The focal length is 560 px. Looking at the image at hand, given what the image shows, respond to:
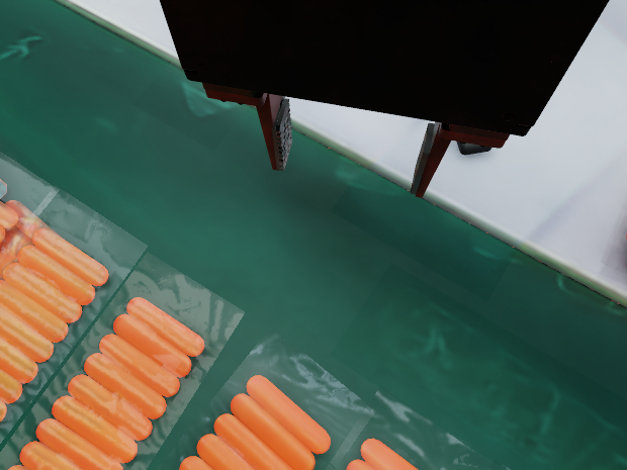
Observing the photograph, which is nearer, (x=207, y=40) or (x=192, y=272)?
(x=207, y=40)

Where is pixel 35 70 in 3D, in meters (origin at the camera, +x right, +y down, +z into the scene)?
(-0.228, -0.135, 0.454)

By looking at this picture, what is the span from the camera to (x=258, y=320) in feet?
1.194

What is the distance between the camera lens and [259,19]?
196 millimetres

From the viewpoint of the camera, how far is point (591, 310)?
0.363 metres

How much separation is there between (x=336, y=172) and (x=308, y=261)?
0.071m

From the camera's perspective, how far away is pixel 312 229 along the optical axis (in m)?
0.390

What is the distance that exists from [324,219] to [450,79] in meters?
0.199

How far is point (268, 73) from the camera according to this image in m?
0.221

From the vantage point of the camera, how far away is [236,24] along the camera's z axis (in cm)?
20.1

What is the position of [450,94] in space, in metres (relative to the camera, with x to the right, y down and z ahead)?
(0.049, -0.051, 0.210)

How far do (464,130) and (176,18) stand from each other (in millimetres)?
120

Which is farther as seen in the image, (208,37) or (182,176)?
(182,176)

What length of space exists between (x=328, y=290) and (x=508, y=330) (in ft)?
0.379

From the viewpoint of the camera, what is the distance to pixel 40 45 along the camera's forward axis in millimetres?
464

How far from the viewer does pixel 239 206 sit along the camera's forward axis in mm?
398

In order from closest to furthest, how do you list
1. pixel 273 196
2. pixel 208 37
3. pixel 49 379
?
pixel 208 37 < pixel 49 379 < pixel 273 196

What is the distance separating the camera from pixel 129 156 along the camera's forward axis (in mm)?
418

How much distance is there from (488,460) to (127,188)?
0.300m

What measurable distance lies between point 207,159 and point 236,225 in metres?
0.060

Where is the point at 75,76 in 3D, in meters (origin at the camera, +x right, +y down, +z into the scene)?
(-0.193, -0.128, 0.450)

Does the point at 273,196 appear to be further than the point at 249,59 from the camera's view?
Yes

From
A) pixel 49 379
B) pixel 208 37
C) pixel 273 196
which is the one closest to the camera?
pixel 208 37
